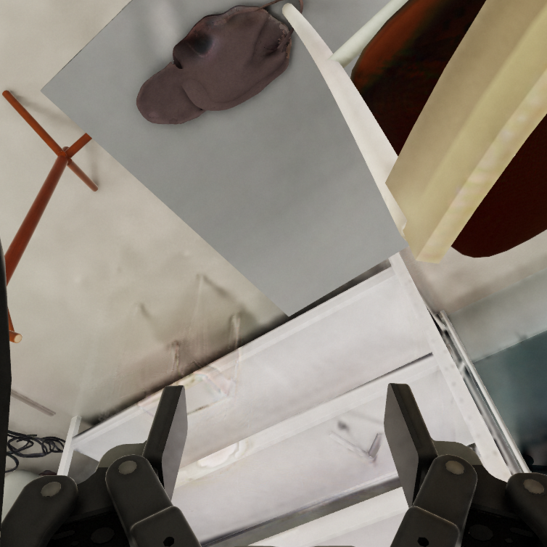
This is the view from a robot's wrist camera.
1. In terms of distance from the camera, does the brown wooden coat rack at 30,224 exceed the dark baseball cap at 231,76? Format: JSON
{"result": true}
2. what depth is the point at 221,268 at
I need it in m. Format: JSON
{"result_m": 2.064}
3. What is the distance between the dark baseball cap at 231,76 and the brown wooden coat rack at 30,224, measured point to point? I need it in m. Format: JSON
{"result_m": 0.647}
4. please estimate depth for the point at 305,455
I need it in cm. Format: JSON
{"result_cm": 186.5}
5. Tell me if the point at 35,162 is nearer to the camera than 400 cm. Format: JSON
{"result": true}
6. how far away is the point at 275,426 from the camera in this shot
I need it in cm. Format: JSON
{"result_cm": 179.4}
